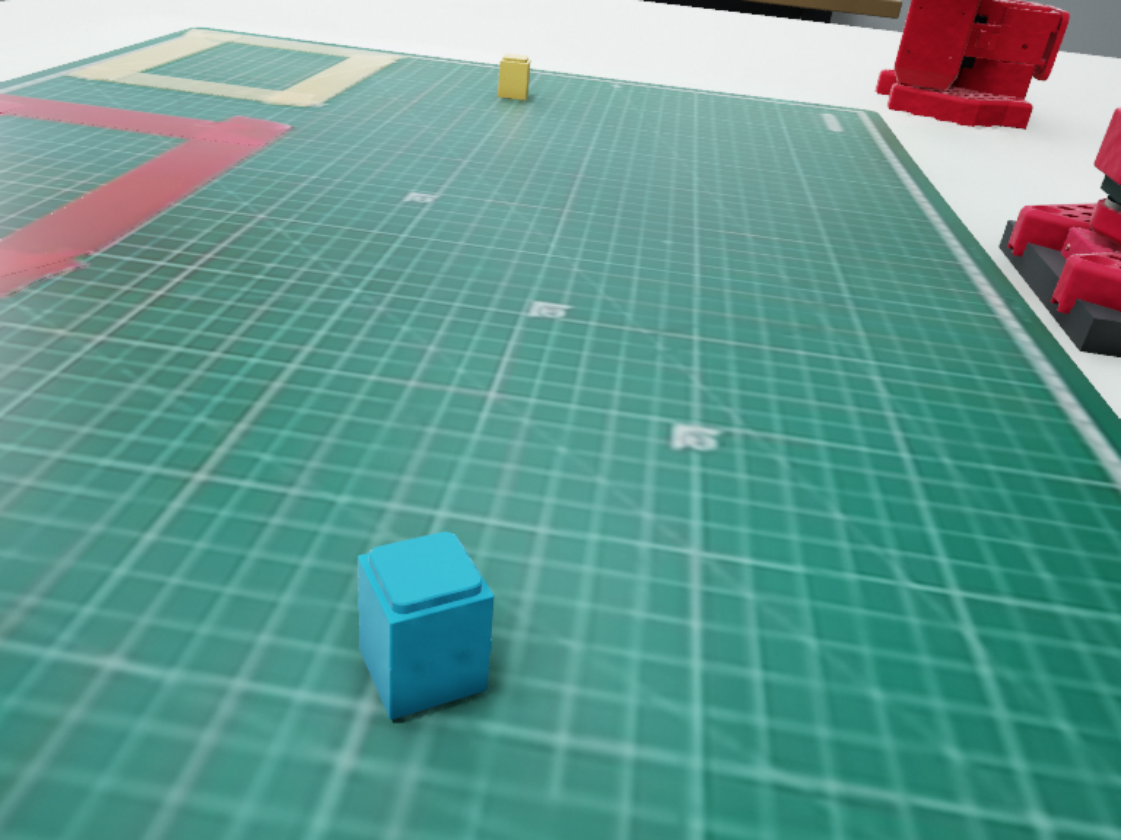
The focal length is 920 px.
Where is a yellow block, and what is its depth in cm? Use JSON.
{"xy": [518, 89], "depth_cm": 51.0}
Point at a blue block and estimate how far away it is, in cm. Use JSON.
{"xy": [444, 617], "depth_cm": 13.1}
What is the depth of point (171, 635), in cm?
14.8
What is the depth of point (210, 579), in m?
0.160
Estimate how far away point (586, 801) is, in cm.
12.9
